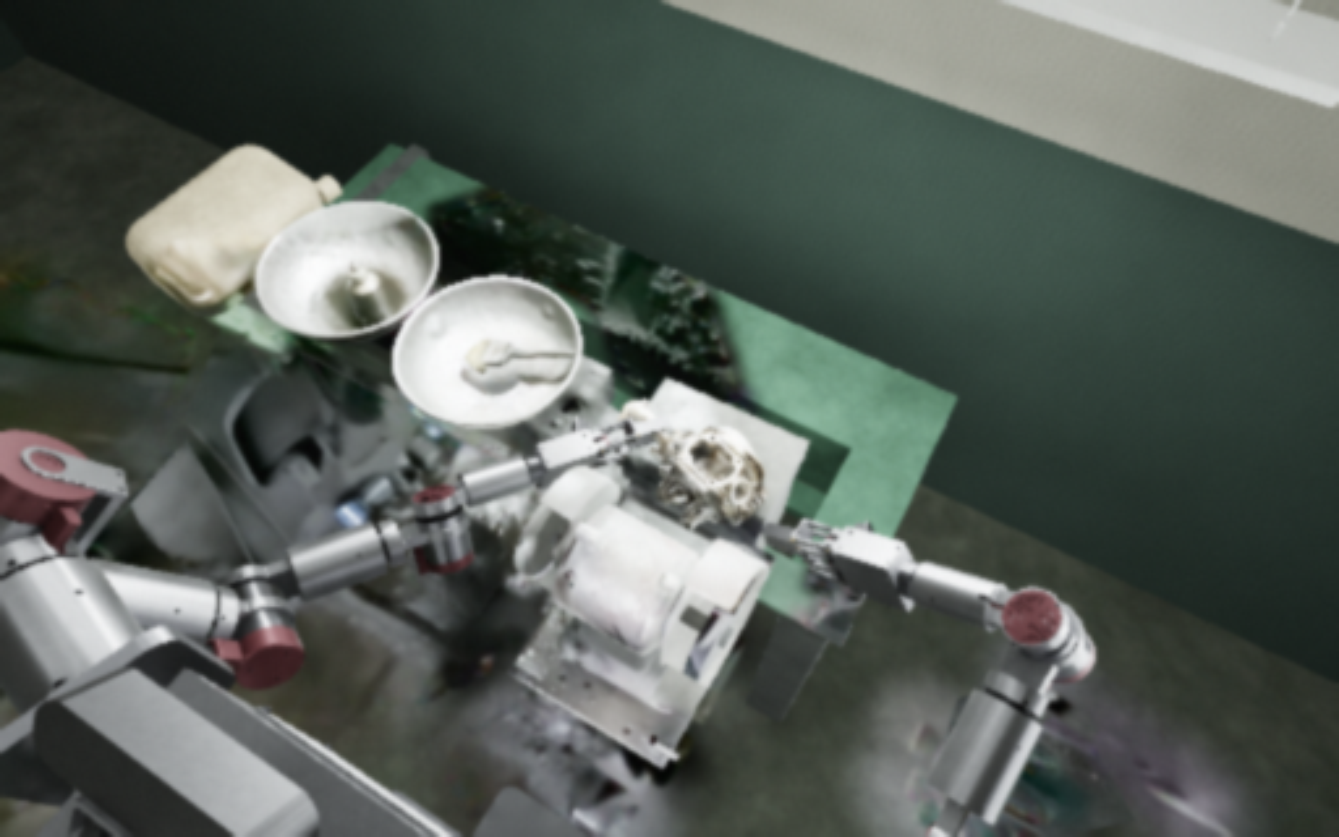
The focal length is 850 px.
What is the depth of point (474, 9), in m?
1.957
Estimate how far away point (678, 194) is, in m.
2.078
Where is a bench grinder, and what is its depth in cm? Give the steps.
Position in the image: (623, 608)
Opposite edges: (553, 549), (731, 646)
Size in the image = √((731 − 553)² + (646 − 549)²) = 203 px
Actual size ≈ 25.2 cm
Depth = focal length × actual size ÷ size in the image = 850 × 25.2 ÷ 203 = 105.5 cm
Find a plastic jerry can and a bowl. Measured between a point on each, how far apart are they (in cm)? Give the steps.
Plastic jerry can: pixel (210, 223), depth ≈ 151.1 cm
Bowl: pixel (385, 234), depth ≈ 162.1 cm
Difference across the image ≈ 27.6 cm
Depth difference = 162.1 − 151.1 = 11.0 cm
Total distance = √(difference across the image² + depth difference²) = √(27.6² + 11.0²) = 29.7 cm
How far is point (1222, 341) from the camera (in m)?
1.608
